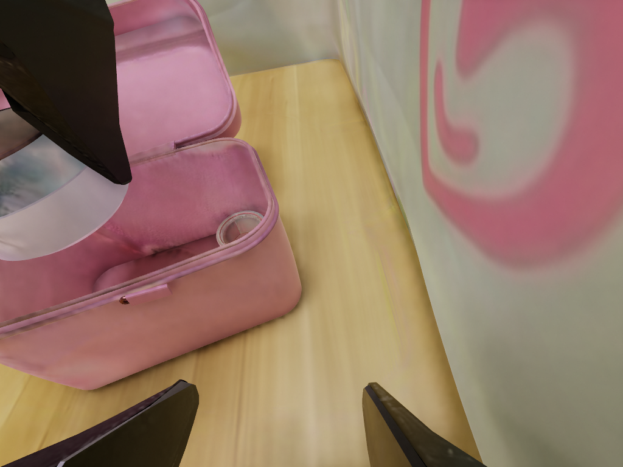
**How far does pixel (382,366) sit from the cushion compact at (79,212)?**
199 mm

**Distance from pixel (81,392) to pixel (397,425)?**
255 mm

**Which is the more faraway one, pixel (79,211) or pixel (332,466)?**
pixel (332,466)

